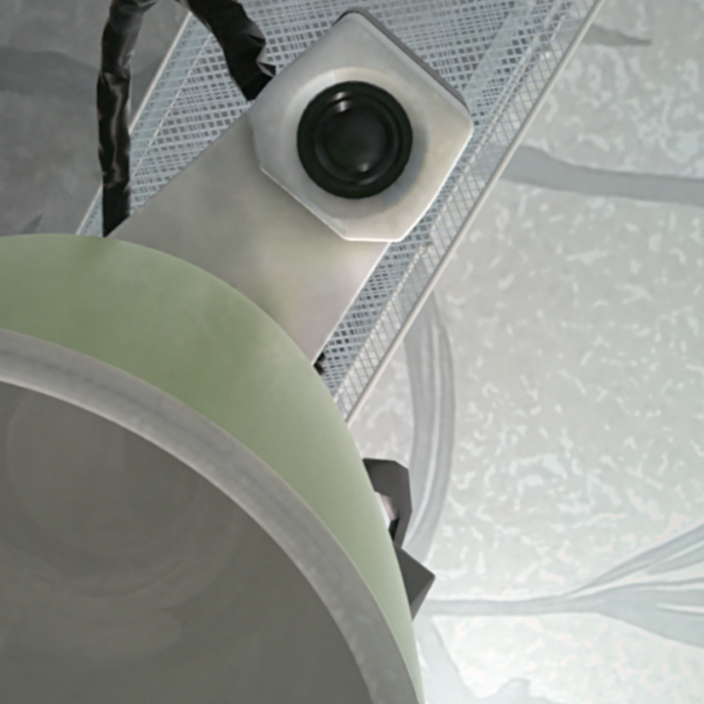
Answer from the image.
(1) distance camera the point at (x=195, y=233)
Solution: I'd estimate 230 mm.
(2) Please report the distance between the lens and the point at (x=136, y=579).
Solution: Around 187 mm.
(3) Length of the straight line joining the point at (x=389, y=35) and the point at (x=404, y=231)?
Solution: ~42 mm
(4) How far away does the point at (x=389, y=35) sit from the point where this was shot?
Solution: I'd say 230 mm.
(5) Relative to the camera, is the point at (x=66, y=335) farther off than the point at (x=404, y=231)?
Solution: No
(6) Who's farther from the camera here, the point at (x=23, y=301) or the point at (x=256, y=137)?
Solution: My answer is the point at (x=256, y=137).
